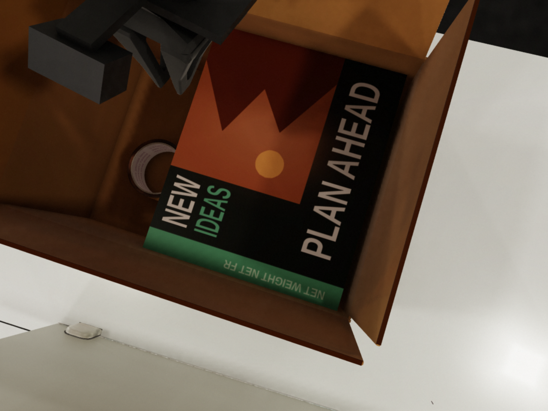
### Straight-line distance, the brown tape roll at (159, 145) to the spot at pixel (24, 175)?
A: 27 centimetres B: 19 centimetres C: 13 centimetres
B

### dist the spot at pixel (227, 66) to the spot at pixel (39, 213)?
A: 74 centimetres B: 122 centimetres C: 27 centimetres D: 45 centimetres
C

### I need to know which of the brown tape roll at (159, 145) and the spot at pixel (185, 7) is farther from the camera.
A: the spot at pixel (185, 7) B: the brown tape roll at (159, 145)
B

### quick check: the spot at pixel (0, 153) or the spot at pixel (168, 16) closer to cam?
A: the spot at pixel (168, 16) B: the spot at pixel (0, 153)
A

### the camera and the spot at pixel (270, 143) less than 70 centimetres apart?
A: Yes B: No
A

### distance the spot at pixel (0, 153) and the spot at pixel (185, 7)
A: 87 centimetres B: 32 centimetres C: 52 centimetres D: 144 centimetres
B

### depth of the spot at pixel (39, 213)
A: 50 centimetres B: 76 centimetres C: 34 centimetres D: 113 centimetres
A

